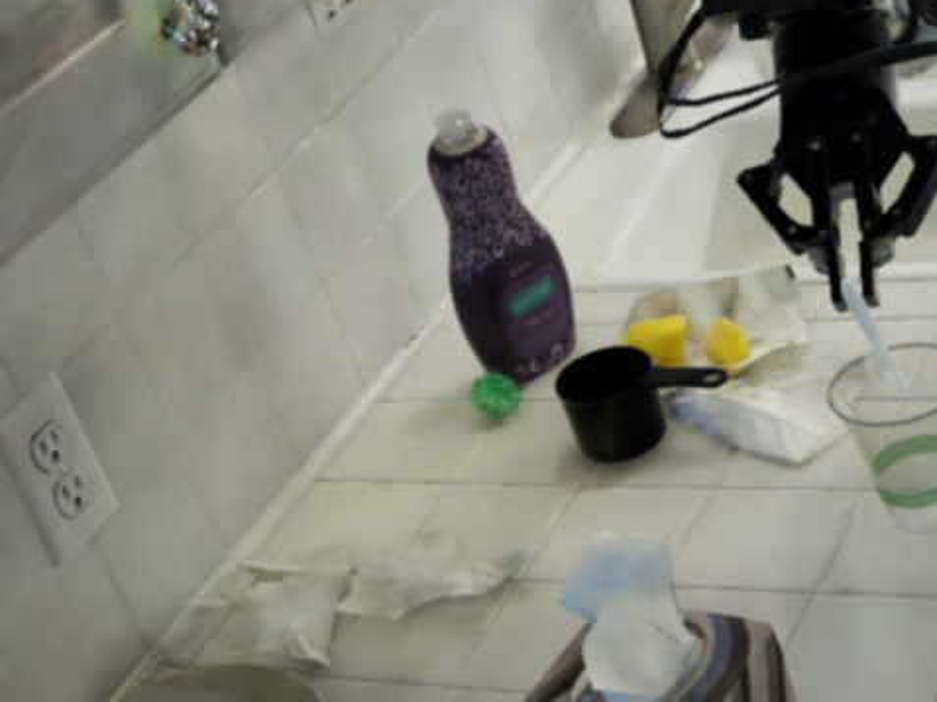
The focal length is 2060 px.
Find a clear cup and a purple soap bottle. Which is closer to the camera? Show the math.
Clear cup: at (914, 488), depth ≈ 134.1 cm
Purple soap bottle: at (505, 278), depth ≈ 165.0 cm
Comparison: 134.1 < 165.0
Closer to the camera: clear cup
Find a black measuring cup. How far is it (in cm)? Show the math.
Pixel: (594, 409)
Opposite edges: (569, 423), (705, 367)
Size in the image = √((705 − 569)² + (423 − 367)²) = 147 px
Actual size ≈ 11.1 cm
Depth = focal length × actual size ÷ size in the image = 2060 × 11.1 ÷ 147 = 155.6 cm
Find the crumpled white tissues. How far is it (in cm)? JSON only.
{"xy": [431, 565], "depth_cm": 149.4}
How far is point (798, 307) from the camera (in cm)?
166.0
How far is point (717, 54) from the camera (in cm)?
217.8
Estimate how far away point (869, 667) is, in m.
1.28
